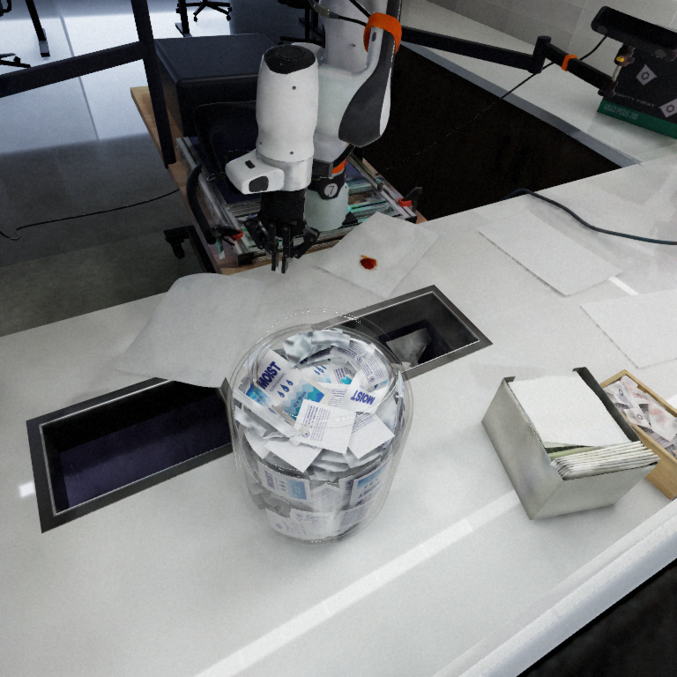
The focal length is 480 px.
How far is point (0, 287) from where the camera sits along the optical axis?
2129 mm

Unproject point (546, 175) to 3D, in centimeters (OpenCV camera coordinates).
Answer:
(80.5, -62.8, 183.5)

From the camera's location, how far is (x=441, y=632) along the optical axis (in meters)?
0.557

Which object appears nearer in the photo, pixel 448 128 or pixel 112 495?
pixel 112 495

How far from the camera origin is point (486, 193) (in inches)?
84.20

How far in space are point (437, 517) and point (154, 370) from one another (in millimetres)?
500

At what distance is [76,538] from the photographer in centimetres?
60.1

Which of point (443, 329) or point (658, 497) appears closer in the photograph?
point (658, 497)

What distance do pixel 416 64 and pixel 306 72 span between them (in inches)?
77.04

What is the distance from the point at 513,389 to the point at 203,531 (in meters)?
0.466

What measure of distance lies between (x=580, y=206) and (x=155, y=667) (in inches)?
52.52

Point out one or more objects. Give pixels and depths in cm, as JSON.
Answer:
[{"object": "steel napkin holder", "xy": [520, 454], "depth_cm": 66.1}, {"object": "white paper sheet", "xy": [644, 330], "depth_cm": 94.4}]

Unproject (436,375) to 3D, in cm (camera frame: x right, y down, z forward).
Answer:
(17.1, 6.5, 82.7)

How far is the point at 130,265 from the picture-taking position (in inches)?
90.40

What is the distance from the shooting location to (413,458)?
0.712 metres

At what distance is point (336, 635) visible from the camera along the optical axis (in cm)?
54.8

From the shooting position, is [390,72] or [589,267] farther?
[589,267]

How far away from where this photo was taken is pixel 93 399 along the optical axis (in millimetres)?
743
